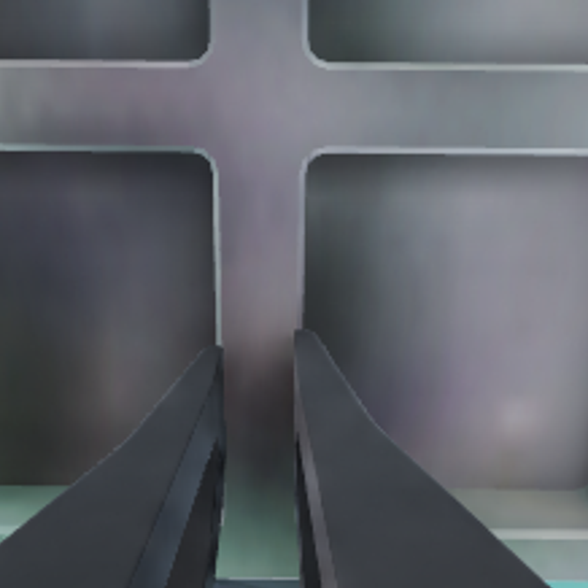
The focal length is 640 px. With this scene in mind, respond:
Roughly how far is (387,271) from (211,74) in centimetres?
4.6

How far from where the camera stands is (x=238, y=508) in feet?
0.366

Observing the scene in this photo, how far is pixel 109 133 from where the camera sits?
0.093 meters

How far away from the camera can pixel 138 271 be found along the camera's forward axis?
0.113 metres

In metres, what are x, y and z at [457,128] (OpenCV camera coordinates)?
(0.024, -0.024, 0.094)

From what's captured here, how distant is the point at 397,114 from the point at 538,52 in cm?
3.0

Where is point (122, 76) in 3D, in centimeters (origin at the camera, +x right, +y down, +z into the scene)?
(-2.5, -3.1, 9.1)

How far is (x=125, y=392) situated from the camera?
4.72 inches

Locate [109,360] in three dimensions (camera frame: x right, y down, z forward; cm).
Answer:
(-3.5, 1.2, 11.8)

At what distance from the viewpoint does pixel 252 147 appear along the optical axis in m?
0.094

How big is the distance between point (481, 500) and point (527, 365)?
0.028 metres

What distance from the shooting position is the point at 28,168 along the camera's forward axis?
108 mm

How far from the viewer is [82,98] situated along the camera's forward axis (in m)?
0.092

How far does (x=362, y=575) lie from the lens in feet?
0.154

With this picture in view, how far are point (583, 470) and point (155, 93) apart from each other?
105mm

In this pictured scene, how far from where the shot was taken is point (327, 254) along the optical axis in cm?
11.3
